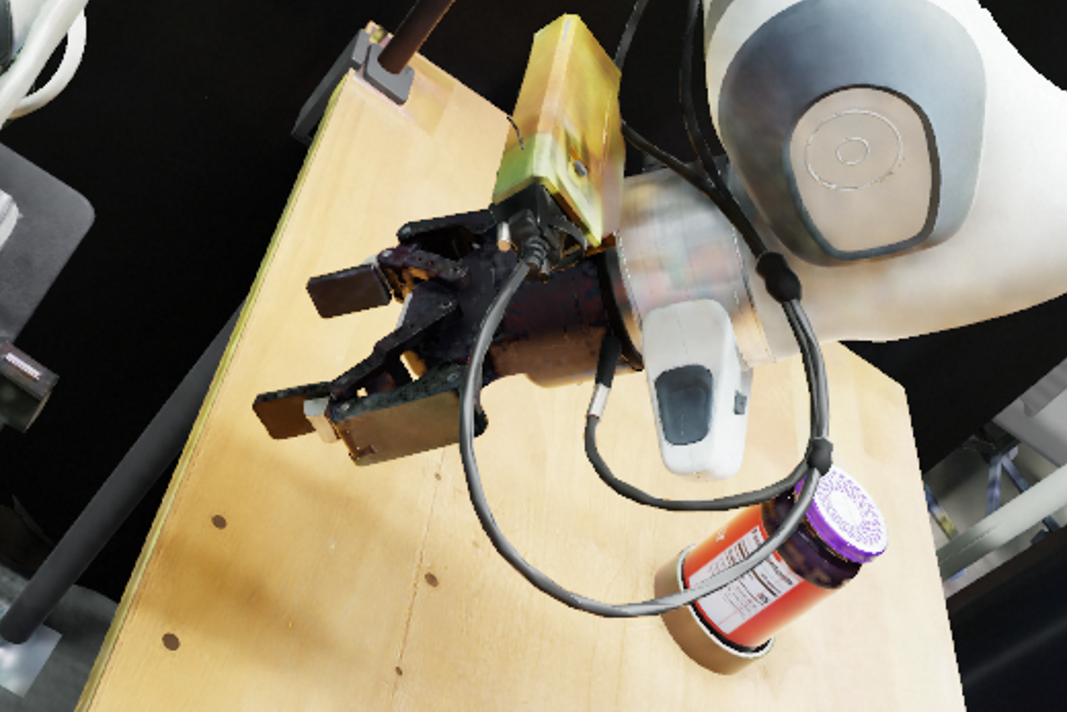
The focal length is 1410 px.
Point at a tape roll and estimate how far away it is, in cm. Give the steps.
Pixel: (698, 643)
Edges: (665, 625), (759, 660)
Size in the image = √((759 − 665)² + (660 − 625)²) = 100 px
Actual size ≈ 6.2 cm
Depth = focal length × actual size ÷ size in the image = 1410 × 6.2 ÷ 100 = 87.4 cm
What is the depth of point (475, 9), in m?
1.164
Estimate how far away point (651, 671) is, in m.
0.842
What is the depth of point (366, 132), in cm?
104.0
